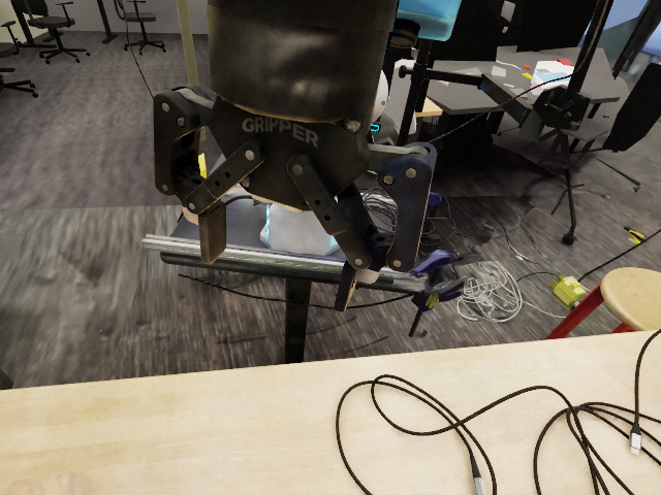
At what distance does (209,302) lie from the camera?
176.8 cm

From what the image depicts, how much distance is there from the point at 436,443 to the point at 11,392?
519mm

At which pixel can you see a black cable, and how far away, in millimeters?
(634,439), 452 millimeters

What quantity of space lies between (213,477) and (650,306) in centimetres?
129.5

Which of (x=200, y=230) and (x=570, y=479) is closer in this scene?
(x=200, y=230)

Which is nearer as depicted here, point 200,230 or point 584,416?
point 200,230

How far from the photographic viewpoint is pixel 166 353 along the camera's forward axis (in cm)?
153.5

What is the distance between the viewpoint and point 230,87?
135mm

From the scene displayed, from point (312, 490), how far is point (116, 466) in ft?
0.699

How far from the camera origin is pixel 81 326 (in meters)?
1.594

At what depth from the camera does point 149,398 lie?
1.407 feet

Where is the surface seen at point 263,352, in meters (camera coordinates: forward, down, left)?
(1.586, 0.472, 0.303)

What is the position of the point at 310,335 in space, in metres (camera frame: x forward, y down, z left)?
(1.677, 0.417, 0.098)

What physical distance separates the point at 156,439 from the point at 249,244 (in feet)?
1.517

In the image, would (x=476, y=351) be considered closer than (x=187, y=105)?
No

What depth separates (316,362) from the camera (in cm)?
49.3

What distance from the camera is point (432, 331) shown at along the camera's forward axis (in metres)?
1.763

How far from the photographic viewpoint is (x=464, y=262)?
2.639 feet
